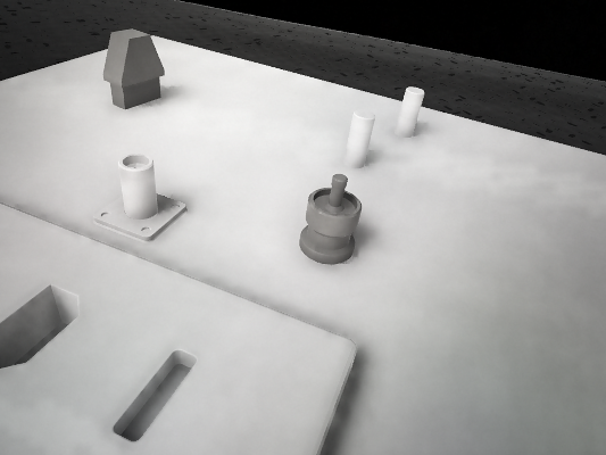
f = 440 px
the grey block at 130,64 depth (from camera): 16.3 centimeters
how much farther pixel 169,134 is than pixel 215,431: 9.2 centimeters
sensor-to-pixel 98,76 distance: 19.4 centimeters
